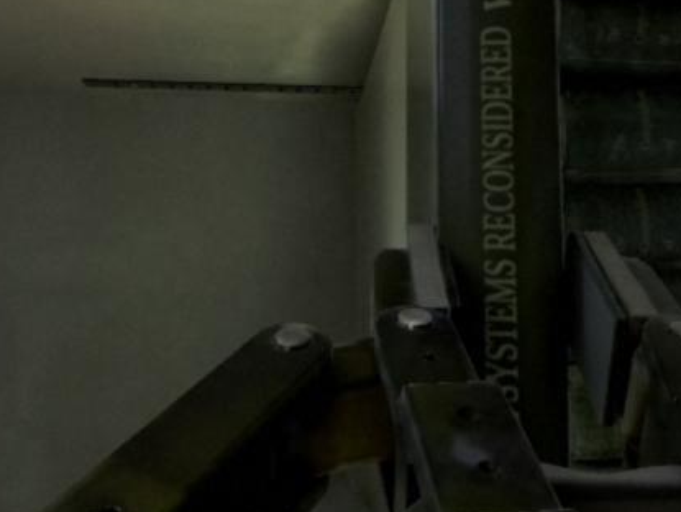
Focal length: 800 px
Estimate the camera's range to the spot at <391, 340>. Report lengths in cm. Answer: 11.7cm
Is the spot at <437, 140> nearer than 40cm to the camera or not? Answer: yes
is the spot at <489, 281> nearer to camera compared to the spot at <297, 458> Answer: no
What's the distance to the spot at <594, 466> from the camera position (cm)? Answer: 48.8cm
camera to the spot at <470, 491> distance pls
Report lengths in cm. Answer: 8.1cm
